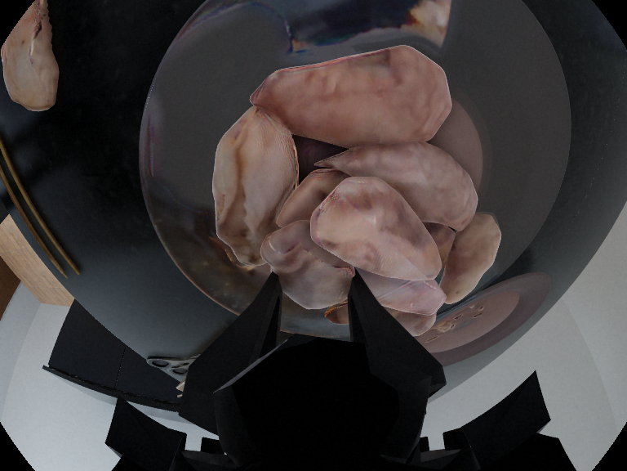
1. How far into the scene is the raw pink chicken at <384, 113>, counting from the camera (meters)?
0.087m
2. Please determine how far apart the raw chicken wing at <365, 222> and the grey kitchen scissors at <171, 366> are. Measure in meters.
0.384m
3. Report the depth value at the bamboo skewer at <34, 232>. Measure in meters.
0.124m
4. Between the raw chicken wing at <365, 222> and the grey kitchen scissors at <171, 366>, which is further from where the shot was taken?
the grey kitchen scissors
